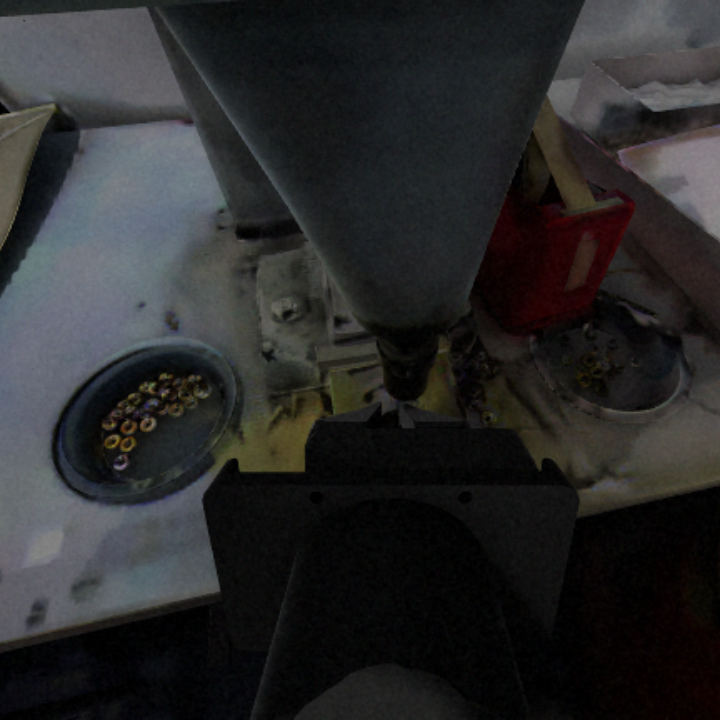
How far would my fingertips travel in a straight line to get to the grey-blue bowl at (79, 464)? Use centimetres. Tell me briefly.
The gap from the gripper tips to the grey-blue bowl at (79, 464) is around 20.4 centimetres.

